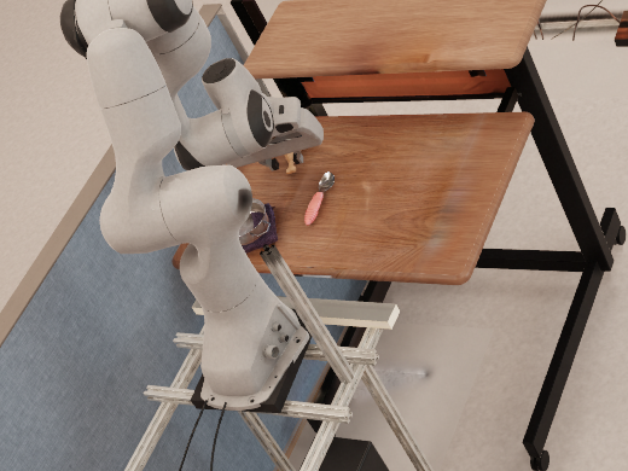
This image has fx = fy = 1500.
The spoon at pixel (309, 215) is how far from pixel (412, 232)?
Best guess: 0.22 meters.
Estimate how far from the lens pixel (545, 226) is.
3.47 meters, roughly.
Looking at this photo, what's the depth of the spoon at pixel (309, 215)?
2.81 meters from the camera.
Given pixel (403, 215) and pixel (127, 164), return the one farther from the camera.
Pixel (403, 215) is further.
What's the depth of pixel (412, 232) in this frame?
That's 2.69 meters.
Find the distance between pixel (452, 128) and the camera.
Roughly 2.84 meters from the viewpoint.
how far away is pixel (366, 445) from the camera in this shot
Roughly 2.64 meters from the viewpoint.
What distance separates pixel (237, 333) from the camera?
It's about 2.50 meters away.
